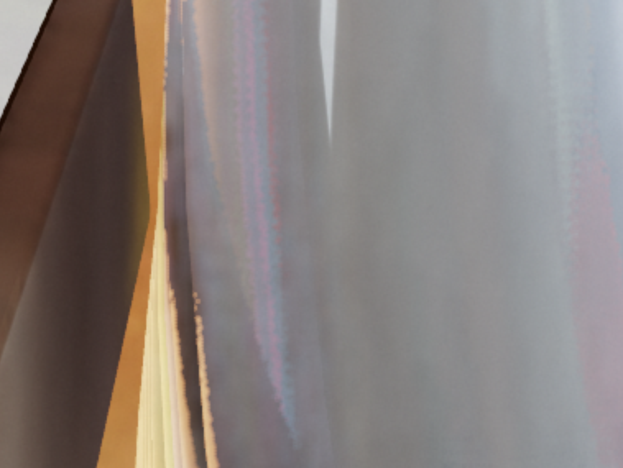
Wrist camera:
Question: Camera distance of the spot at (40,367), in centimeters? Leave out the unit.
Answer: 5.3

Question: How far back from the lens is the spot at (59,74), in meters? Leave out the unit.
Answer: 0.066

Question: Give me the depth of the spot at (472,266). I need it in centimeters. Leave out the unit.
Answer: 4.4

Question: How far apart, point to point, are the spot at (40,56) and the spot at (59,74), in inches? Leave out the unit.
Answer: 0.1

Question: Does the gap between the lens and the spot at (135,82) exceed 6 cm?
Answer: Yes

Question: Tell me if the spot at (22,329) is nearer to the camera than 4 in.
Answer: Yes

